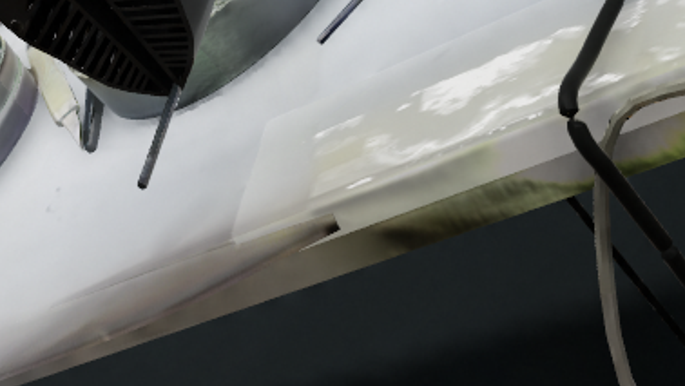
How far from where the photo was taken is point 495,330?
146.9 cm

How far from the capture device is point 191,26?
0.369 m

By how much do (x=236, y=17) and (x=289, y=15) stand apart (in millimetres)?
18

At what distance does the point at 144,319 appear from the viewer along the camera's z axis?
41.3 centimetres

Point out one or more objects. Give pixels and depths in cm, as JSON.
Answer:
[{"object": "black power cord", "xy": [600, 160], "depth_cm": 32.4}, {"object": "beige cord", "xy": [626, 377], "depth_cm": 35.2}, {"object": "thin rod", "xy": [167, 111], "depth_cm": 37.6}]

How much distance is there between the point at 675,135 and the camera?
1.110 ft

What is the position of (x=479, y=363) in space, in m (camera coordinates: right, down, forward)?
(0.135, 0.170, 1.451)

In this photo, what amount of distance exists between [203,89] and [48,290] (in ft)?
0.269

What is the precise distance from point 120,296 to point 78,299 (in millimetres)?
17

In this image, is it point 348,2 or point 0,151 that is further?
point 0,151

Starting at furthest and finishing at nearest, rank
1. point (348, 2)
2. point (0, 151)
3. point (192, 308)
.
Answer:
point (0, 151), point (348, 2), point (192, 308)

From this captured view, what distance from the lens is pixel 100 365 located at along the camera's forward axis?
6.222ft

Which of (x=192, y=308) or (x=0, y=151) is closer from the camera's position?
(x=192, y=308)

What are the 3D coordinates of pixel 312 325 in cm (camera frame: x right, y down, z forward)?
(-3.5, 15.4, 166.6)

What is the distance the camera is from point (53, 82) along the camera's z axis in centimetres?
54.8

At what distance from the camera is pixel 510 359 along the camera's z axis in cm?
142.7

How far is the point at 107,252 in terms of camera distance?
0.431 metres

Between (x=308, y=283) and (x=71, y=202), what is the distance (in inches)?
4.38
